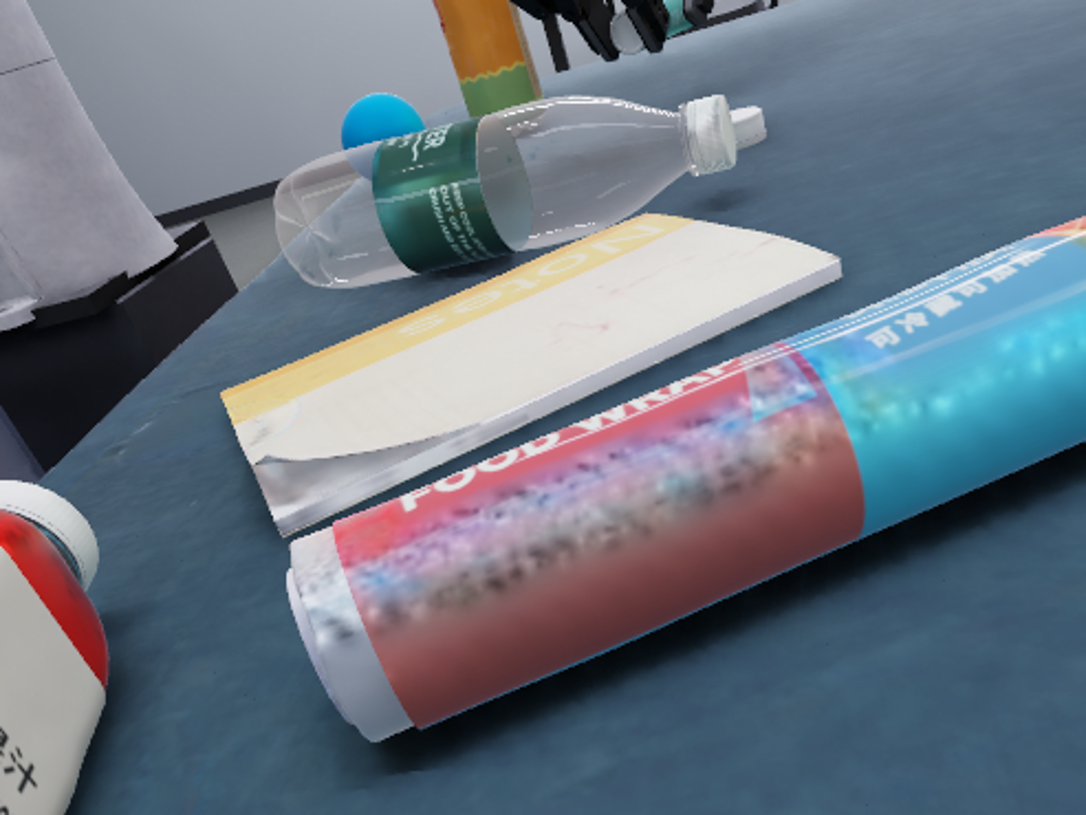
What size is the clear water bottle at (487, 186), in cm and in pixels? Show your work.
Real span ≈ 20.9 cm
Edges: (277, 239), (689, 136)
Span in pixels = sqrt((689 - 277)^2 + (239 - 136)^2) = 425 px
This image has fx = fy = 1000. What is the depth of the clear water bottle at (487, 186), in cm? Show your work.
Depth = focal length * real span / span in pixels = 1000 * 20.9 / 425 = 49.2 cm
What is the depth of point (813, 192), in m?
0.446
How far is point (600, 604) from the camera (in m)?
0.191
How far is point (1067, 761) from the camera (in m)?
0.156
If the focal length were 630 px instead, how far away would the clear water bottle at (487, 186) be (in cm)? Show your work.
Depth = focal length * real span / span in pixels = 630 * 20.9 / 425 = 31.0 cm
